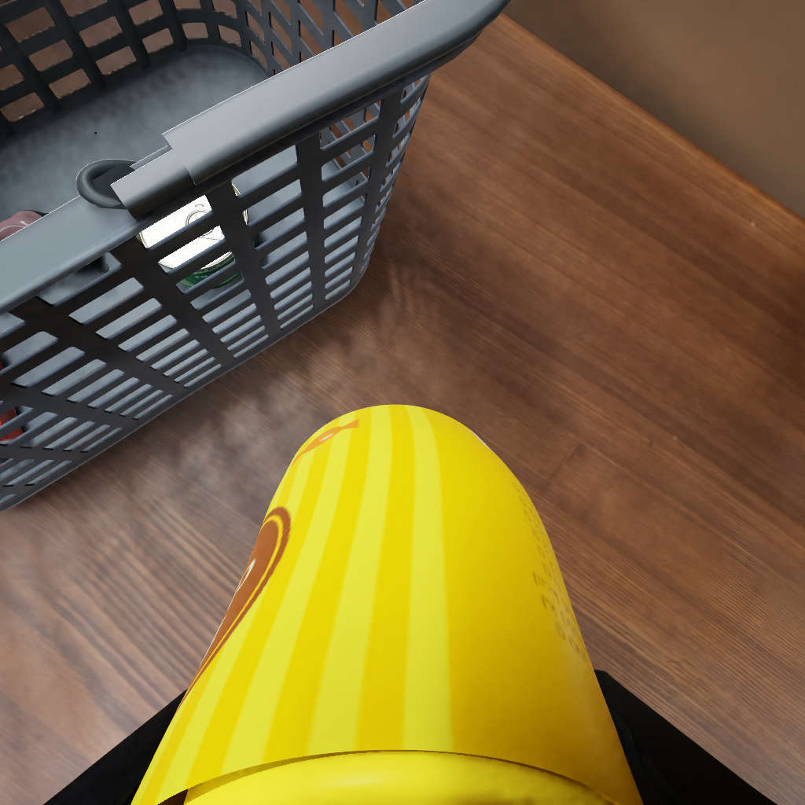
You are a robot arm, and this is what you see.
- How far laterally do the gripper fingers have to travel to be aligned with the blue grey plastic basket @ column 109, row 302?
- left 19.7 centimetres
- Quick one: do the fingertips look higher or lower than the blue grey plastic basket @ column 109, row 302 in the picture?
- lower
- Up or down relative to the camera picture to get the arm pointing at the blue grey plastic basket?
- up
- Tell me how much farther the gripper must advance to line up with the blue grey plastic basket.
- 33.5 centimetres
